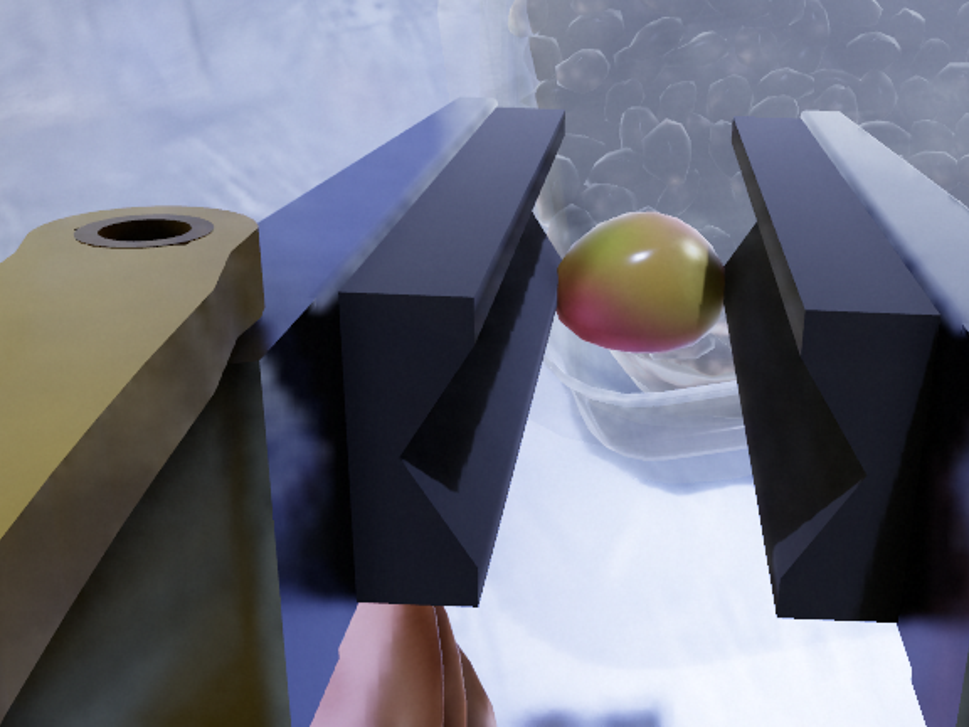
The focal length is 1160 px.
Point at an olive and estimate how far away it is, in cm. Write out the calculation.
Location: (608, 275)
Opposite edges: (640, 212), (640, 352)
Size in pixels = 352 - 212 = 140 px
Real size: about 1.6 cm
Depth = focal length * real size / size in pixels = 1160 * 1.6 / 140 = 13.3 cm
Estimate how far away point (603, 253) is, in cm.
12.4
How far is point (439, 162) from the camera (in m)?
0.094
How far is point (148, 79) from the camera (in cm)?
27.5
